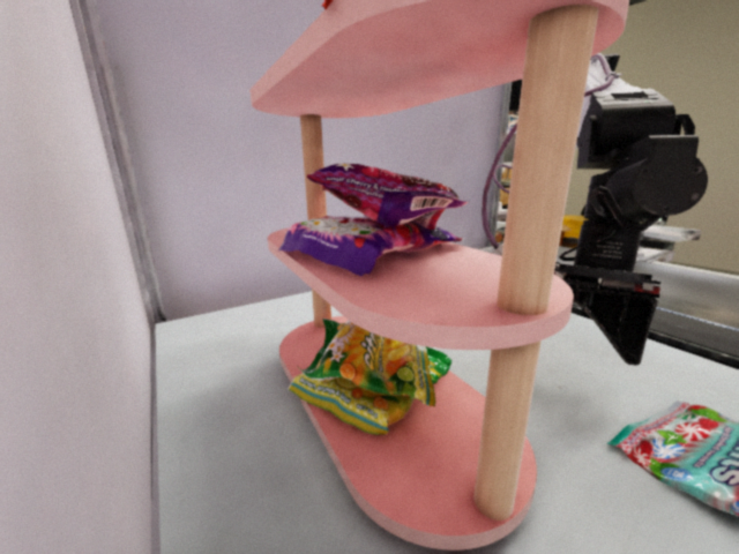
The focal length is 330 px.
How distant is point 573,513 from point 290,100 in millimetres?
473

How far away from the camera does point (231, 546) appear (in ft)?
0.86

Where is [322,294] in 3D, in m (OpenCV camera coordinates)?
(-0.037, 0.014, 0.267)

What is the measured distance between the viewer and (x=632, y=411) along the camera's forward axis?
0.40 m

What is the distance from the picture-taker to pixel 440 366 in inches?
17.16

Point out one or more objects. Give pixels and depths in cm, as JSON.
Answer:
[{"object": "purple candy bag", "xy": [382, 189], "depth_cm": 27.4}, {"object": "green yellow candy bag", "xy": [404, 365], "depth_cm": 35.6}, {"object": "teal candy bag", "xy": [685, 447], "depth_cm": 33.0}]

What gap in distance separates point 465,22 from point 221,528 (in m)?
0.39

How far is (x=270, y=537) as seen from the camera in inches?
10.58

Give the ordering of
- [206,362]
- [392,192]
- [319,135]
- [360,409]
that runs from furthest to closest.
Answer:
1. [206,362]
2. [319,135]
3. [360,409]
4. [392,192]

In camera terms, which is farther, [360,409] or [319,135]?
[319,135]

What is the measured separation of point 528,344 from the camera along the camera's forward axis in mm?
204

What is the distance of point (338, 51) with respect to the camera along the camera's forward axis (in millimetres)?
206

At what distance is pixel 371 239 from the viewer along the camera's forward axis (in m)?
0.27

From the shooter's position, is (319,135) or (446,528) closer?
(446,528)

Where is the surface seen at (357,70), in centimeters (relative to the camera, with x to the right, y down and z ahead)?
(-0.9, -15.4, 25.0)

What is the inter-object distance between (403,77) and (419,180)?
8.2cm

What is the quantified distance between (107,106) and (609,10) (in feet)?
2.34

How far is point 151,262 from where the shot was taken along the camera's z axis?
0.66 m
